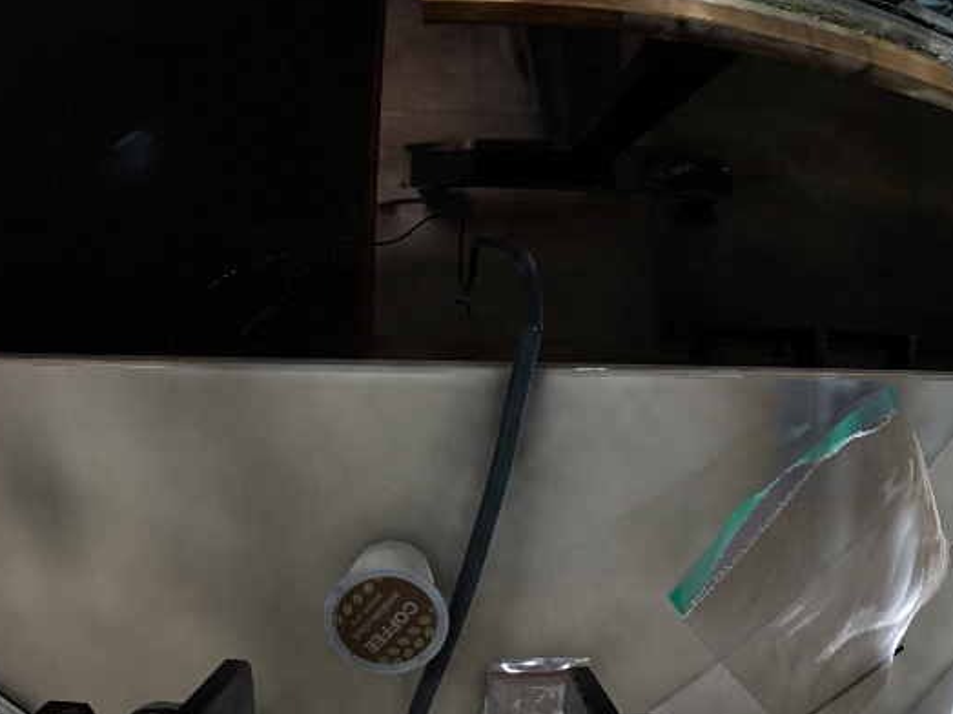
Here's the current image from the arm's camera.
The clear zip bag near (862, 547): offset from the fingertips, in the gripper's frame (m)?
Move the gripper 0.195 meters right, 0.018 meters up and 0.046 meters forward.
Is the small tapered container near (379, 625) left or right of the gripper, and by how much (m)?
0.014 meters left or so.
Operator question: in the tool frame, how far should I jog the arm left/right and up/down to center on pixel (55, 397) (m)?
In the gripper's own frame, pointing the fingers straight at pixel (55, 397) calls for a shift of 0.183 meters left and 0.087 meters up.
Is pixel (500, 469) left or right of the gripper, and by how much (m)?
0.033 meters right or so.
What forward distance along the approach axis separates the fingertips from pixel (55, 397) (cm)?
It's 8.6 centimeters.
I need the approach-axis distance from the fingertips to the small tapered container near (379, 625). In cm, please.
Estimated 5.7 centimeters.
